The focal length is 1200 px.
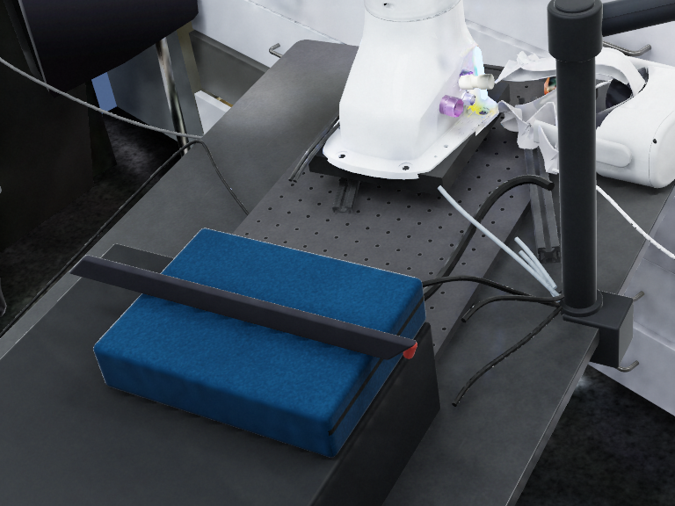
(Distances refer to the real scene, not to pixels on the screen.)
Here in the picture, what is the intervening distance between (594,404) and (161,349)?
1274mm

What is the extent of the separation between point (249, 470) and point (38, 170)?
189.0 cm

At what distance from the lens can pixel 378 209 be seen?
1.36 m

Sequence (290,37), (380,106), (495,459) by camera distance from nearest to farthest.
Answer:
(495,459)
(380,106)
(290,37)

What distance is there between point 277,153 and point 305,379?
0.61 metres

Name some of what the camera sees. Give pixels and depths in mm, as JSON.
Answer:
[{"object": "blue rectangular box", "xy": [185, 360], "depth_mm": 983}, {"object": "thin dark flat panel", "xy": [181, 288], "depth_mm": 1023}]

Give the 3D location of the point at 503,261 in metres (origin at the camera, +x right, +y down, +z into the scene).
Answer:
(0.177, 0.009, 1.278)

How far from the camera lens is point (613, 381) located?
7.034 feet

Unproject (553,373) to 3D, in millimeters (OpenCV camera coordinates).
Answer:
(205, 115, 1137)

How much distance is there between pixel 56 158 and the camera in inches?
107.60

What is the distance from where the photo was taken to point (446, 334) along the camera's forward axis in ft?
3.89

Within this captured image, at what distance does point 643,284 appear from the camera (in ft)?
6.02

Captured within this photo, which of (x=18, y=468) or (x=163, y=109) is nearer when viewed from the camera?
(x=18, y=468)

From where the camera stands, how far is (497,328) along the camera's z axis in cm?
119.7

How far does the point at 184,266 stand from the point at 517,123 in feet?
1.70

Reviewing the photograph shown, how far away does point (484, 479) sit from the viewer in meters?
1.05

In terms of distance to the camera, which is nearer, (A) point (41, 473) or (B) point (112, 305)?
(A) point (41, 473)

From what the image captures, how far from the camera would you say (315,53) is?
169.7cm
